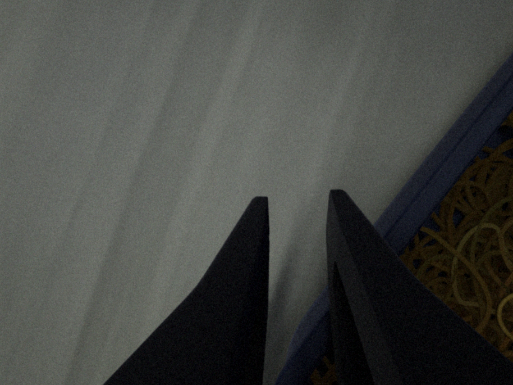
Which of the spot at pixel (x=97, y=104) and the spot at pixel (x=204, y=177) has the smaller distance to the fingertips? Use a full sentence. Between the spot at pixel (x=97, y=104) and the spot at pixel (x=204, y=177), my fingertips are closest to the spot at pixel (x=204, y=177).
How far am I from the spot at pixel (x=47, y=222), measured at the fingertips? Use a full sentence. The gap from the gripper tips to the spot at pixel (x=47, y=222) is around 139 millimeters.
